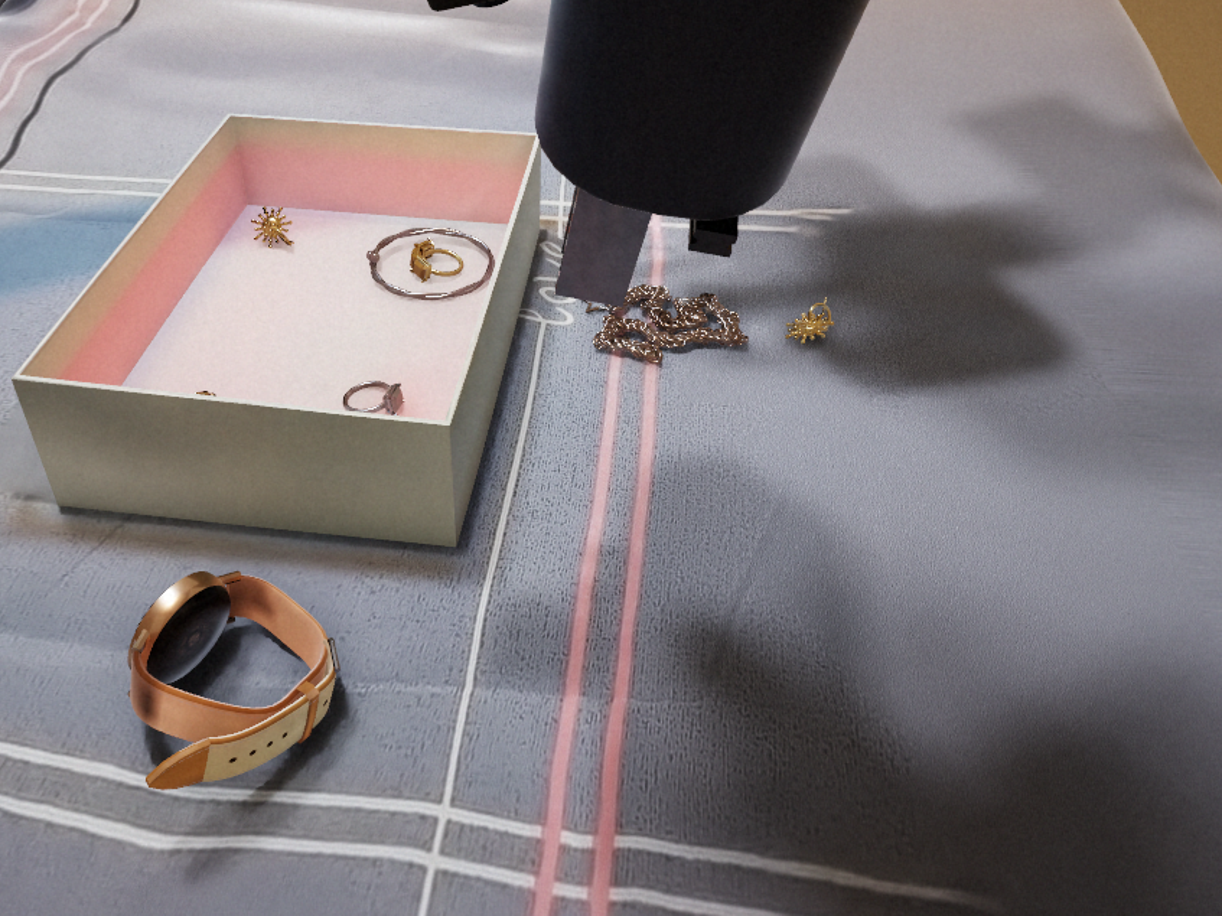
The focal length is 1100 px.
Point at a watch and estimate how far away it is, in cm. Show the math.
Position in the image: (159, 641)
Edges: (128, 693), (335, 648)
Size in pixels = √((335 − 128)² + (693 − 648)²) = 212 px
True size ≈ 5.9 cm
Distance from the camera = focal length × true size ÷ size in pixels = 1100 × 5.9 ÷ 212 = 30.6 cm
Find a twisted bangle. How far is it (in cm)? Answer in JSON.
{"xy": [414, 231], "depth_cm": 51.3}
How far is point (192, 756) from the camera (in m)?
0.29
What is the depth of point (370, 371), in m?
0.44
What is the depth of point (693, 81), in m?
0.16
